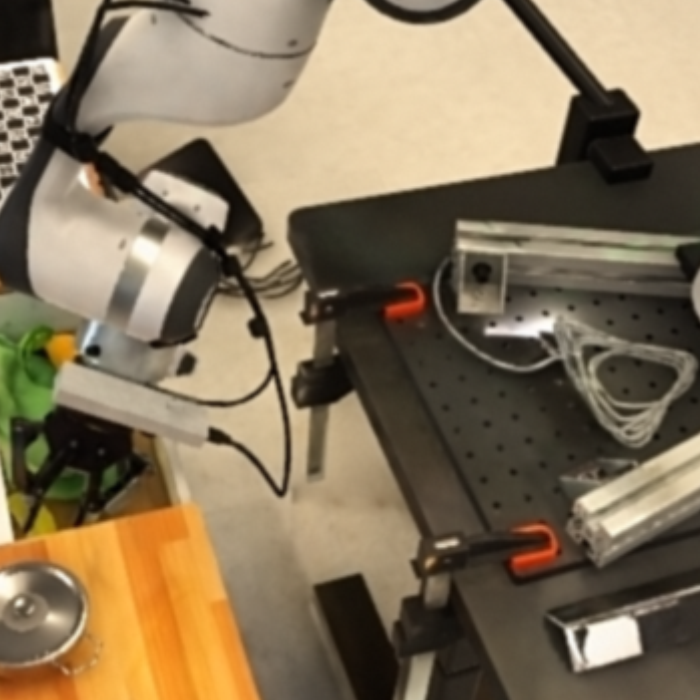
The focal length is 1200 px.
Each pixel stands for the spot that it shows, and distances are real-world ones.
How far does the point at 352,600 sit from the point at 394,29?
59.71 inches

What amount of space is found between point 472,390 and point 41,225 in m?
0.363

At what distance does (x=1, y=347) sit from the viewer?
128.3cm

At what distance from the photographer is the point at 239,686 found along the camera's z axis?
3.138ft

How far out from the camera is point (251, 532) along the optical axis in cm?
174.6

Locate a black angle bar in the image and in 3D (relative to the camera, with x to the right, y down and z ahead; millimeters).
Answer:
[678,594], at (233, 173, 838)

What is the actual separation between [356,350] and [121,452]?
254mm

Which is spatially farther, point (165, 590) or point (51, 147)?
point (165, 590)

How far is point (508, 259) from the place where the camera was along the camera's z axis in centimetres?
104.4

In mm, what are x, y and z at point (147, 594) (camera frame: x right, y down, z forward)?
(-171, 207, 1010)

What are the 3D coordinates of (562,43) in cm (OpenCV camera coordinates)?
(21.5, -31.0, 121.8)

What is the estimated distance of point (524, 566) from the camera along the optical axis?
0.857 metres

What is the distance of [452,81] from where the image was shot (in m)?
2.584

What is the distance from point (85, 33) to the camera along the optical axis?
2608 mm

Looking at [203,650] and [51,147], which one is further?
[203,650]

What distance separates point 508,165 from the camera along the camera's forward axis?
239.3cm

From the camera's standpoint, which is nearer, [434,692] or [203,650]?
[203,650]

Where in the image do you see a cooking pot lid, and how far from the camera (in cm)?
[25,614], 94.1 cm

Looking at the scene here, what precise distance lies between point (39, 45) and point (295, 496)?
0.829 metres
